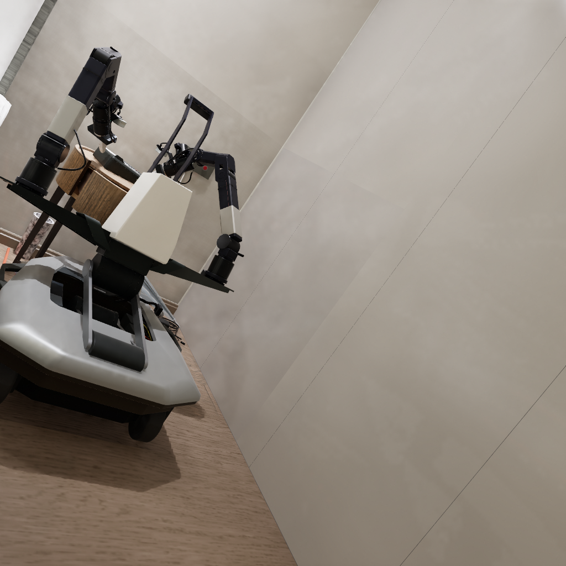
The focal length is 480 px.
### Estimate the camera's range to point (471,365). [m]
From the viewpoint of this photo, point (471,365) is 1.28 m away.

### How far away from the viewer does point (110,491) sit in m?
In this image, the depth of point (110,491) is roughly 1.23 m.

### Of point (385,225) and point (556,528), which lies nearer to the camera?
Looking at point (385,225) and point (556,528), the camera sits closer to point (556,528).

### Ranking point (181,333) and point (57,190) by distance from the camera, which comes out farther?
Of the pair point (181,333) and point (57,190), the one farther out is point (181,333).

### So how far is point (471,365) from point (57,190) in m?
The actual distance between point (471,365) and point (57,190) is close to 1.62 m.

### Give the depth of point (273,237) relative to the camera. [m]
Seen from the camera, point (273,237) lies at a depth of 2.20 m.

